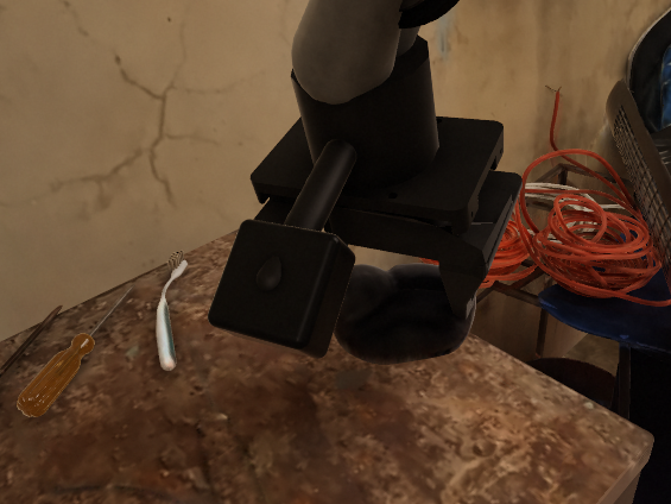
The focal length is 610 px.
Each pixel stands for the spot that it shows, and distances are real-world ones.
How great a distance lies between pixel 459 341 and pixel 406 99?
13.4 centimetres

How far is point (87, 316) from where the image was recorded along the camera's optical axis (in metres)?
0.440

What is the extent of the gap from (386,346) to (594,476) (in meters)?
0.118

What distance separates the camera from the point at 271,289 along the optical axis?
0.695 feet

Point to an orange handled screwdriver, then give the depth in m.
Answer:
[54, 373], 0.366 m

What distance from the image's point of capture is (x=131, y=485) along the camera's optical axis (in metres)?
0.315

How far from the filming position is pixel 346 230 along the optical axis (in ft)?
0.887

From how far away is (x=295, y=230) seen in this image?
8.56 inches

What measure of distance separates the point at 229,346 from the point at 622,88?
0.744 metres

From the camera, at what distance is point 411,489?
0.299m

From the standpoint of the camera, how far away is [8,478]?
0.325 meters

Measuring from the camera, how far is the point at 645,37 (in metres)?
1.012

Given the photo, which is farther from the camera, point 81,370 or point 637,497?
point 637,497

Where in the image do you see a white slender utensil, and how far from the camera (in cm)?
(164, 347), 39.1 cm

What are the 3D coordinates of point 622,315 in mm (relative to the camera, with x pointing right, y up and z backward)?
(287, -63, -613)

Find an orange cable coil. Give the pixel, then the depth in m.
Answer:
[577,285], 0.600 m

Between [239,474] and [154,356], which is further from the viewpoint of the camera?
[154,356]

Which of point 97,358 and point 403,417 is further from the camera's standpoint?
point 97,358

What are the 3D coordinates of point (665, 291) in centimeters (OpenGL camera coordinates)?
(34.3, -4.1, -63.9)

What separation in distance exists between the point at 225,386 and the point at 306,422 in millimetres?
60
